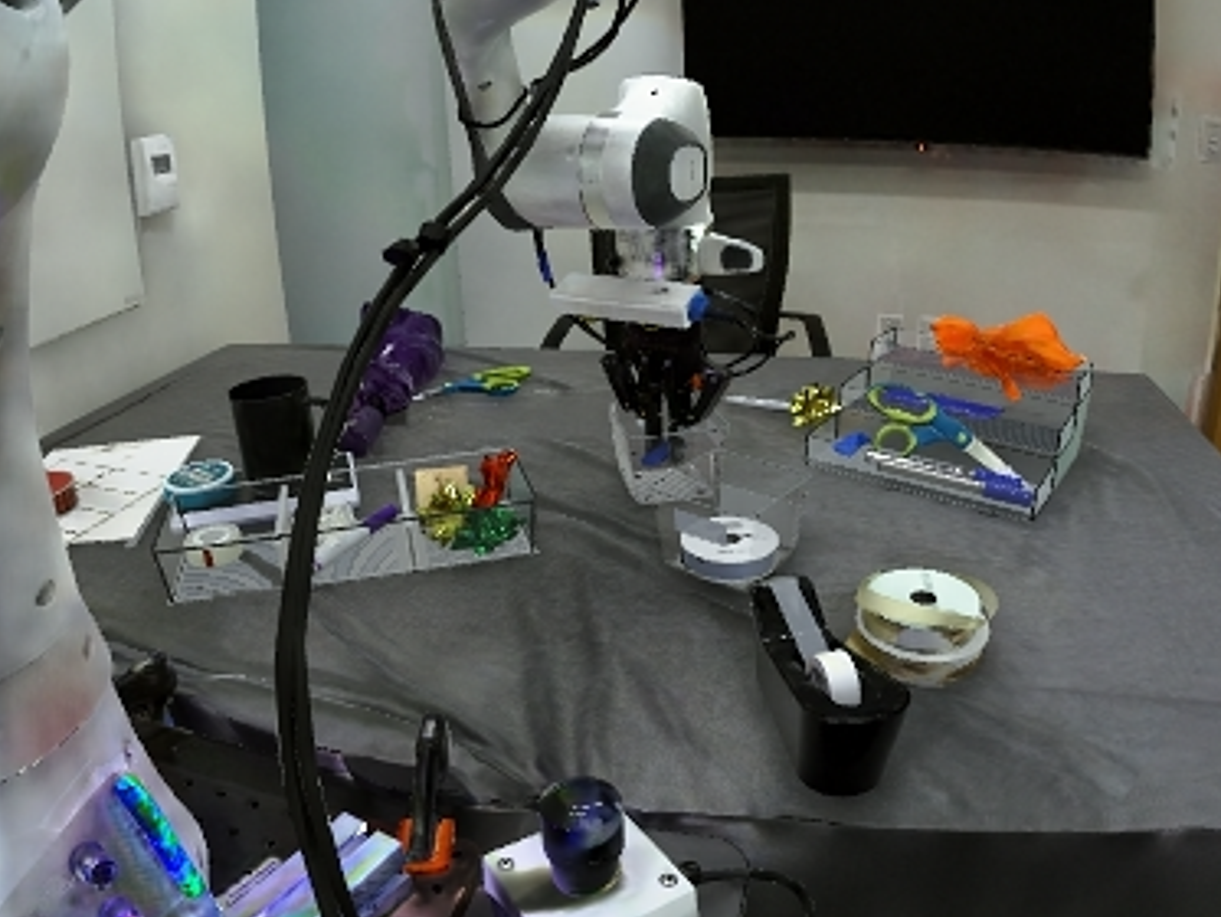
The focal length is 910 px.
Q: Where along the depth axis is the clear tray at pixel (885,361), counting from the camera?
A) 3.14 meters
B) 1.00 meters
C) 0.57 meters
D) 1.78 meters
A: B
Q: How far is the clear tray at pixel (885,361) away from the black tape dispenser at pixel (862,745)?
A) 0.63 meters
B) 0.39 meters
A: A
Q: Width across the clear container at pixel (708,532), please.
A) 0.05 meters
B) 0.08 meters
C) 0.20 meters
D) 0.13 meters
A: D
